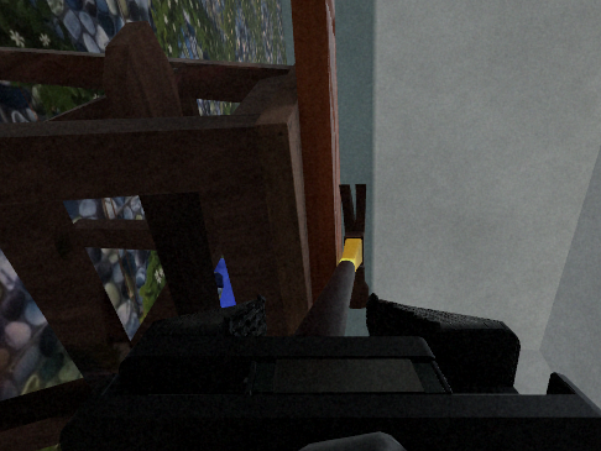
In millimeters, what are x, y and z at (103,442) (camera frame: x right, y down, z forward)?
(-36, 39, 67)

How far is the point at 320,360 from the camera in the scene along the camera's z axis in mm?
80

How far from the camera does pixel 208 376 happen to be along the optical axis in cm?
8.2

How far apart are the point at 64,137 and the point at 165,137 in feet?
0.16

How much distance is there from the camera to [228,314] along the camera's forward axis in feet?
0.36

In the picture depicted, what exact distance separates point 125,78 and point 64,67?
24.9 centimetres

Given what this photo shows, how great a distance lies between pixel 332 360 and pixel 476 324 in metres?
0.04

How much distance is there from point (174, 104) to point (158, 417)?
32.0 cm

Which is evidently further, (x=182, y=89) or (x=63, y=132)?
(x=182, y=89)

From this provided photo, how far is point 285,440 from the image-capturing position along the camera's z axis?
0.07m

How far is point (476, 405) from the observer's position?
68 millimetres

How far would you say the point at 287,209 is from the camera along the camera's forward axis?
224 millimetres

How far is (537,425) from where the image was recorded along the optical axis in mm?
65

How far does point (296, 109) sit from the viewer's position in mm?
231

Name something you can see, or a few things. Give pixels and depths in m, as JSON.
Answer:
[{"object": "brown wooden board", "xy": [323, 151], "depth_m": 0.248}, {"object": "small wooden stool", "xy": [245, 182], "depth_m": 0.221}]

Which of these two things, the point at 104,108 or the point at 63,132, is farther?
the point at 104,108

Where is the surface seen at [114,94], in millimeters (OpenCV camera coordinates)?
(-132, -93, 270)

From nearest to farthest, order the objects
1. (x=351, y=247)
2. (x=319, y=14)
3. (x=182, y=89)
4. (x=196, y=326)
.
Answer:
1. (x=196, y=326)
2. (x=319, y=14)
3. (x=351, y=247)
4. (x=182, y=89)
